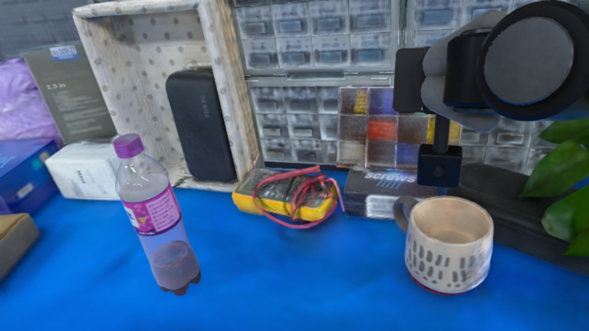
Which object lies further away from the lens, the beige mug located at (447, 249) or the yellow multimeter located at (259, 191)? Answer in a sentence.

I think the yellow multimeter.

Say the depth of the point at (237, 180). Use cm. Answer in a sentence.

It's roughly 73 cm from the lens.

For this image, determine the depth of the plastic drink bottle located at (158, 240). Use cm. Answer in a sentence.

It's 46 cm away.

